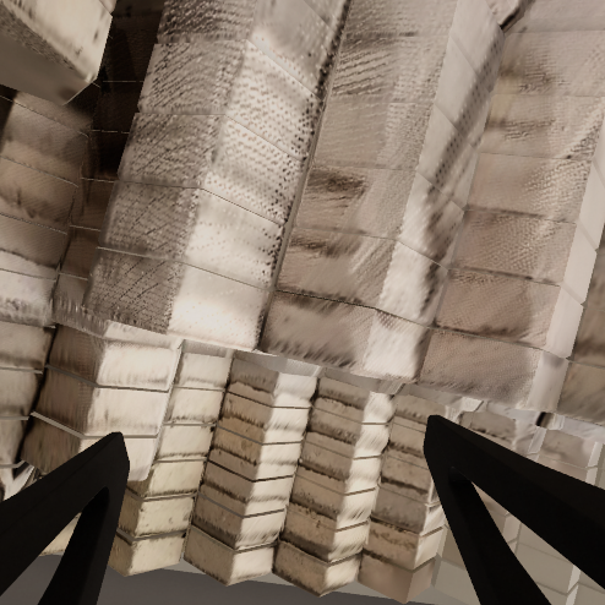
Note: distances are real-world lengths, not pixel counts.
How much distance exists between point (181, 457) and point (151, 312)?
495mm

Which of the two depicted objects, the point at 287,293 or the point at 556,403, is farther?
the point at 556,403

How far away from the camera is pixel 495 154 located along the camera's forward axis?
479 mm

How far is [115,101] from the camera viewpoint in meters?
0.519

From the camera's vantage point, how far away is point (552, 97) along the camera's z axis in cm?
46.9

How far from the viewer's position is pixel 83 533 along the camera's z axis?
3.37 inches

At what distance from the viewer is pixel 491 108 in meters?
0.486

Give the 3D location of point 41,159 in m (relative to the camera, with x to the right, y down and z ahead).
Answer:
(-0.365, -0.197, 0.494)

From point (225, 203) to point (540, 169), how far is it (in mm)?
371

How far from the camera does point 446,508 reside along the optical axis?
103 millimetres

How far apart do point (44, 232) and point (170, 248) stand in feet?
0.940

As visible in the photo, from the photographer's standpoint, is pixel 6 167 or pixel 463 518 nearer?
pixel 463 518

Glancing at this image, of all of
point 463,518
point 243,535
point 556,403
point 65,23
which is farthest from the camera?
point 243,535

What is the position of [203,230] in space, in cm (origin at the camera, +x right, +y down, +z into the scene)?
(-9.8, -6.9, 35.9)

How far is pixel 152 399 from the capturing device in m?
0.579

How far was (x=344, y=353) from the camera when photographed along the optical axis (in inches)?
15.59

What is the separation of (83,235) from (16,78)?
0.632 ft

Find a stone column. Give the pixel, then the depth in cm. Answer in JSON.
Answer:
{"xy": [550, 195], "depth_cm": 45.9}
